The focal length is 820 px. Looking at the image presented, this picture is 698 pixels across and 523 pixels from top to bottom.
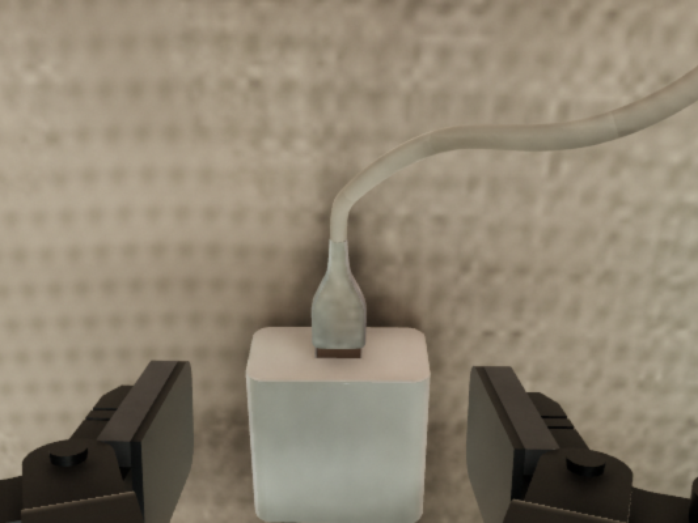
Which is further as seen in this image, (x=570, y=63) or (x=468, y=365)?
(x=468, y=365)

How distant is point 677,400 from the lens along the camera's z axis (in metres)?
0.252

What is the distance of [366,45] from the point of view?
20.4 cm

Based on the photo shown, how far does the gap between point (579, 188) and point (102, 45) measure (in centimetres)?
12.9

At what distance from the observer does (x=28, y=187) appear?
22.1 centimetres

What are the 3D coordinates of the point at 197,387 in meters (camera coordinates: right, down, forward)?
(-0.047, 0.039, 0.251)

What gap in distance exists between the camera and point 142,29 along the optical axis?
0.202 meters

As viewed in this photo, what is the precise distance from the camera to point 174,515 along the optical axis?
27.6 cm

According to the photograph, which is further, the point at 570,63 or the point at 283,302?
the point at 283,302

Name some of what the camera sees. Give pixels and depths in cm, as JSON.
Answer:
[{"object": "white cable", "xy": [633, 117], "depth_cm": 12.3}, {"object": "cable plug", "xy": [331, 334], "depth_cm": 22.1}]

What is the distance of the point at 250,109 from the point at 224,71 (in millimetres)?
12

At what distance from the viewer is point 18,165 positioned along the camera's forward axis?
0.717 ft

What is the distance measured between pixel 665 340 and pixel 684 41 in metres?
0.087

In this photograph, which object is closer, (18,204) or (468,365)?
(18,204)

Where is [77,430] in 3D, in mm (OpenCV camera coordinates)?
(-43, 27, 129)

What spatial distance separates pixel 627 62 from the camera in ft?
0.674

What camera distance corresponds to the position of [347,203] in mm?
187

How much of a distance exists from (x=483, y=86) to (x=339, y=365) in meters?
0.082
